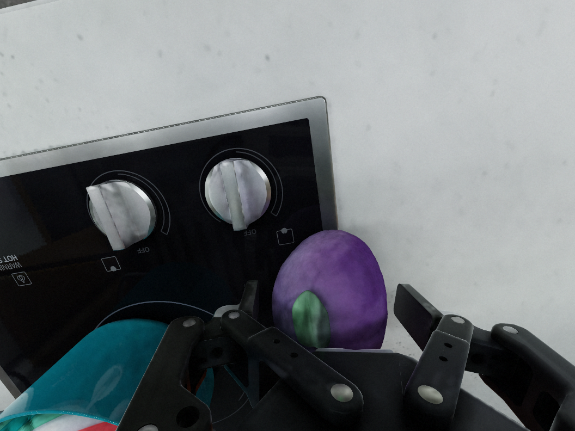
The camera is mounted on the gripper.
**Question:** Quick one: is the stove knob near column 117, row 206 under 30 millimetres wide?
**Answer:** nope

**Question:** How far is the stove knob near column 117, row 206 from me, looking through this camera, in mm? Leave out the unit.
**Answer:** 151

